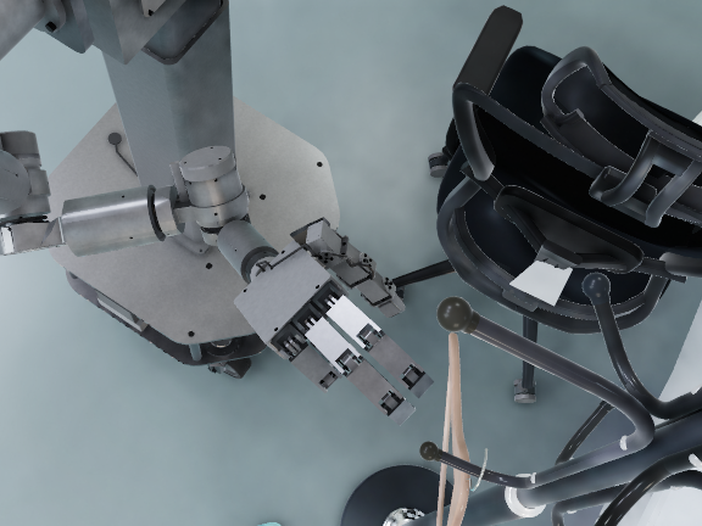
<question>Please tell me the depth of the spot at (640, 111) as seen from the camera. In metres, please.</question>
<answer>approx. 0.99 m</answer>
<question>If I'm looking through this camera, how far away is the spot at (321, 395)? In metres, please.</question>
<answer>approx. 2.02 m</answer>
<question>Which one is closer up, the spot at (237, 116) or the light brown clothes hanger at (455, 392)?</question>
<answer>the light brown clothes hanger at (455, 392)</answer>
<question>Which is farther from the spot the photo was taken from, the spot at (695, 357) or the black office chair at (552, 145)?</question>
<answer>the spot at (695, 357)</answer>
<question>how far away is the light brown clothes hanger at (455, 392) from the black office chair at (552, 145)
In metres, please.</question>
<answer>approx. 0.36 m</answer>
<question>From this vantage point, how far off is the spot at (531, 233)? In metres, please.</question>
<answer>approx. 1.49 m</answer>
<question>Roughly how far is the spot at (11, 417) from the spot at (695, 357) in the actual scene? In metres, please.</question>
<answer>approx. 1.86 m</answer>
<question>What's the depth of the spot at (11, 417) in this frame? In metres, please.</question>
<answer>approx. 1.92 m</answer>
